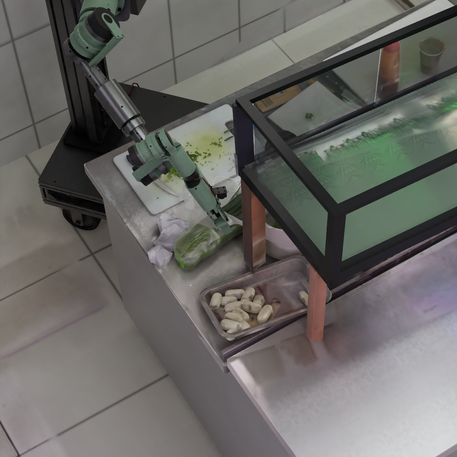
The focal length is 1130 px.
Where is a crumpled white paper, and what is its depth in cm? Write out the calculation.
Position in the image: (161, 243)
Edge pixels: (150, 261), (176, 217)
Size in the image = sqrt((176 - 150)^2 + (261 - 217)^2) = 51 px
Real size ≈ 14.3 cm
Depth = focal length * real size / size in the image = 1130 * 14.3 / 51 = 316.8 cm
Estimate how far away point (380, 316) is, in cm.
298.2
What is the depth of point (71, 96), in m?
3.953
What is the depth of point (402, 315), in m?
2.982
